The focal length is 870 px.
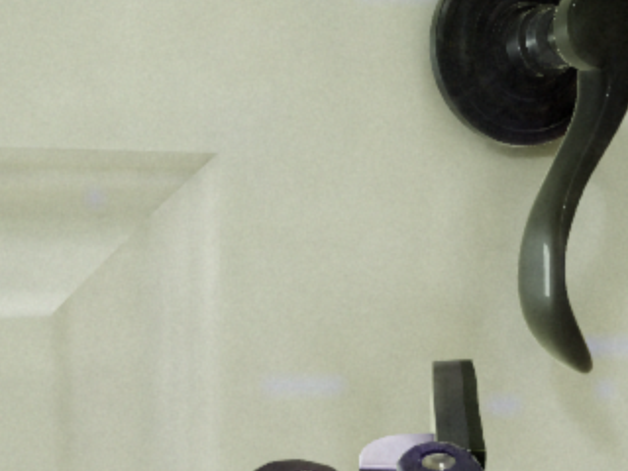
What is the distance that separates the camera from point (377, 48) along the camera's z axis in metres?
0.279

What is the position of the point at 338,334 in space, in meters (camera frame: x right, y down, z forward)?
(0.009, 0.032, 0.282)

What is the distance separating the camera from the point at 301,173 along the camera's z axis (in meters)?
0.275

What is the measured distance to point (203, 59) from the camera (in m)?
0.266

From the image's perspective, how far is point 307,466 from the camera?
120 mm

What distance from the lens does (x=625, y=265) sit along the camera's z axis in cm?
30.6

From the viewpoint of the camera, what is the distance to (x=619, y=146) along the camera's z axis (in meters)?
0.303

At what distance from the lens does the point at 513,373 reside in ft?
0.977

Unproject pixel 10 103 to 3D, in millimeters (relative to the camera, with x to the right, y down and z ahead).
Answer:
(-83, -37, 254)

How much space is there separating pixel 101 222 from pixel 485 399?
140 millimetres

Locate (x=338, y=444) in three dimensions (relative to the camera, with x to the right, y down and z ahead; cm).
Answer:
(0.9, 6.9, 28.4)

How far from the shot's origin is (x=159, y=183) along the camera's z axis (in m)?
0.271

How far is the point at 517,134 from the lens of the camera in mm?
286
